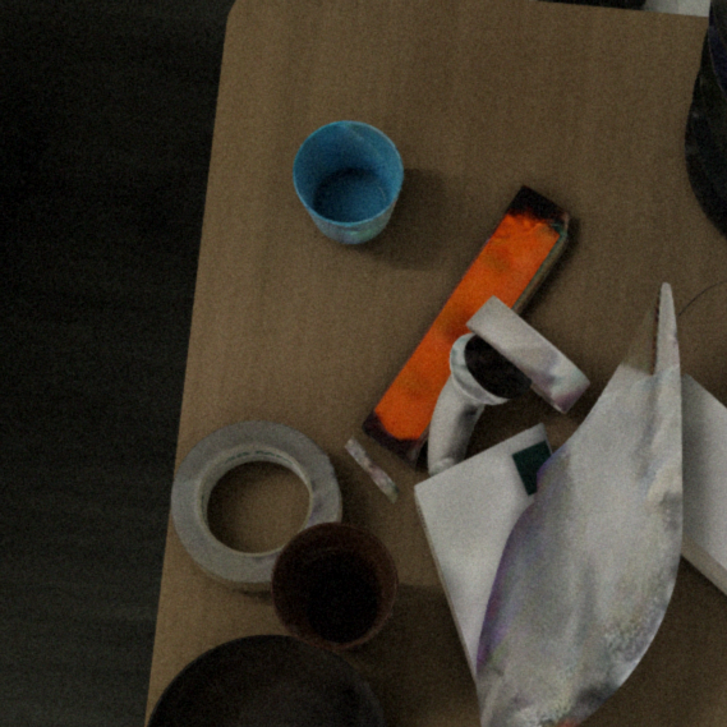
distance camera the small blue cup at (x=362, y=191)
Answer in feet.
5.2 ft

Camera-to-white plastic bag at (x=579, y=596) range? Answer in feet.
4.7 ft

